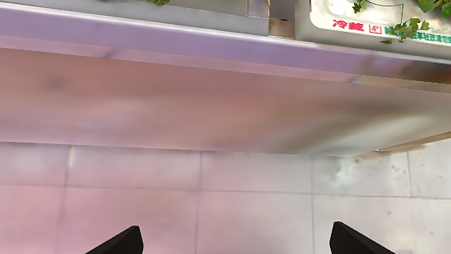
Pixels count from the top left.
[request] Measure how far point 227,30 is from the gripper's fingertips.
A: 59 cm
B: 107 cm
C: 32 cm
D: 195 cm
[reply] C
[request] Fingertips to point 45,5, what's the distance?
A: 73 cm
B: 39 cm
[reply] B
